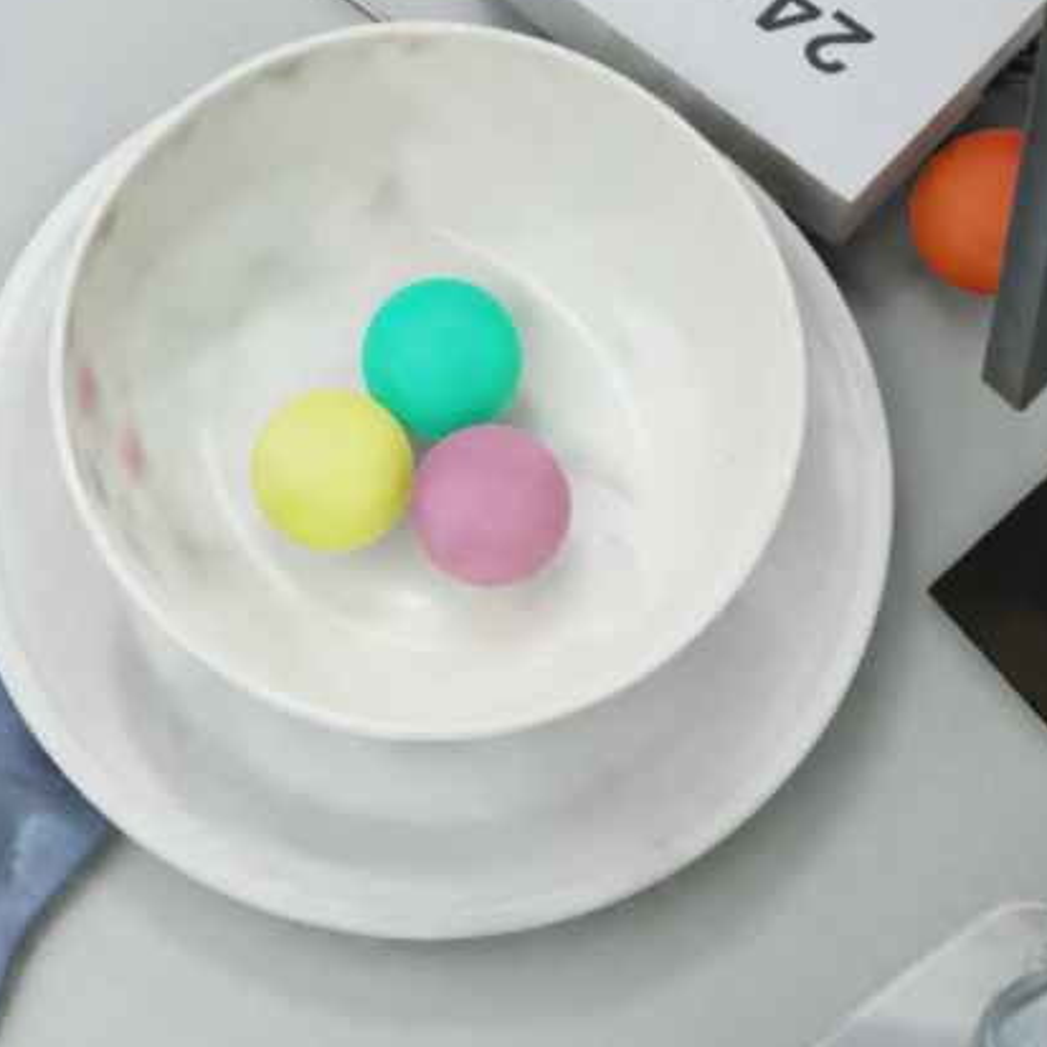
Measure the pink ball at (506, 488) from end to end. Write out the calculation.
True span ≈ 3.9 cm
Edge pixels: (433, 562), (547, 448)
Span in the image = √((547 - 433)² + (562 - 448)²) = 161 px
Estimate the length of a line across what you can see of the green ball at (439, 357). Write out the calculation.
True span ≈ 3.9 cm
Edge pixels: (365, 383), (517, 330)
Span in the image = √((517 - 365)² + (383 - 330)²) = 161 px
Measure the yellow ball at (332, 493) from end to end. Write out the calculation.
True span ≈ 3.9 cm
Edge pixels: (332, 387), (332, 552)
Span in the image = 552 - 387 = 165 px
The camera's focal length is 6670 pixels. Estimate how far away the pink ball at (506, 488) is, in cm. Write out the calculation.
Distance = focal length · true span / span in the image = 6670 · 3.9 / 161 = 161.6 cm
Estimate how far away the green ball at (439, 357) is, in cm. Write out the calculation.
Distance = focal length · true span / span in the image = 6670 · 3.9 / 161 = 161.6 cm
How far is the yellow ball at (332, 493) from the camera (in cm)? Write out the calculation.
Distance = focal length · true span / span in the image = 6670 · 3.9 / 165 = 157.7 cm
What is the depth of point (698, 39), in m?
1.639
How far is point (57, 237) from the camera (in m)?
1.623
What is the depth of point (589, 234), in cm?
162.7
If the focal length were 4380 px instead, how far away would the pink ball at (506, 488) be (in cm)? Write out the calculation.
Distance = focal length · true span / span in the image = 4380 · 3.9 / 161 = 106.1 cm
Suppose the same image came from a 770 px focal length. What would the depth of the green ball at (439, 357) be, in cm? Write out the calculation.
Distance = focal length · true span / span in the image = 770 · 3.9 / 161 = 18.7 cm
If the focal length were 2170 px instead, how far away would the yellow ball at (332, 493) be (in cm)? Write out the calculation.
Distance = focal length · true span / span in the image = 2170 · 3.9 / 165 = 51.3 cm
